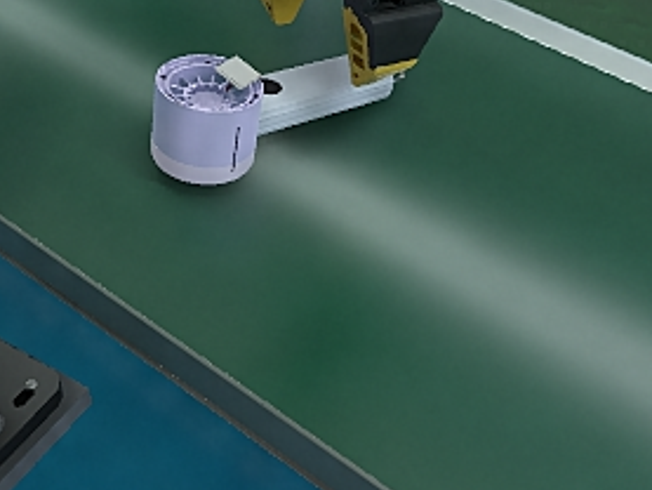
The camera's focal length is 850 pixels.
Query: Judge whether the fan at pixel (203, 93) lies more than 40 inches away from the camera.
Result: No
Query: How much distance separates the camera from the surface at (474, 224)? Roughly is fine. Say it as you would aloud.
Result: Twenty-one inches
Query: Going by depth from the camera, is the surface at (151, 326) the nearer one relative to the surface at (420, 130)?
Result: Yes
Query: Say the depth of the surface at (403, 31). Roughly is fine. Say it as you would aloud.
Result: Nineteen inches
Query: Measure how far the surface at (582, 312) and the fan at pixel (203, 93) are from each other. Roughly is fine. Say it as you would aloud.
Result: Ten inches
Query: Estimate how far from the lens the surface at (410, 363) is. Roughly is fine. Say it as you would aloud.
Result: Eighteen inches
